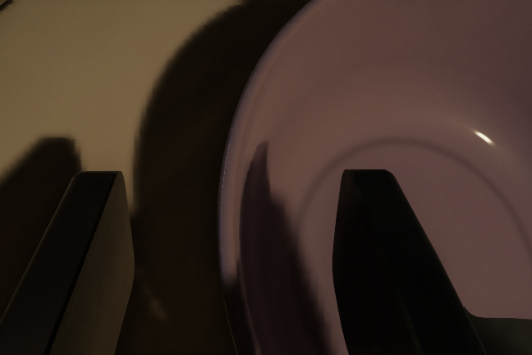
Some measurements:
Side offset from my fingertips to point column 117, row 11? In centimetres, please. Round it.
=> Looks like 3 cm to the left.
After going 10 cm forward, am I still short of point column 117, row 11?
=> No.
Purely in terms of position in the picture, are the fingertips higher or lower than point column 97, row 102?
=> In the picture, the fingertips appear lower than point column 97, row 102.
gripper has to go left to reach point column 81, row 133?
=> Yes.
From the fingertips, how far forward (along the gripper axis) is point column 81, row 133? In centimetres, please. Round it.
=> 4 cm more.
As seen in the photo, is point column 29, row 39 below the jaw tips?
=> No.
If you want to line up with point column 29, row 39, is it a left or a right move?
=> For point column 29, row 39, it's left.
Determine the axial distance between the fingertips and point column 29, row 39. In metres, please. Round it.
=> 0.05 m along the approach axis.
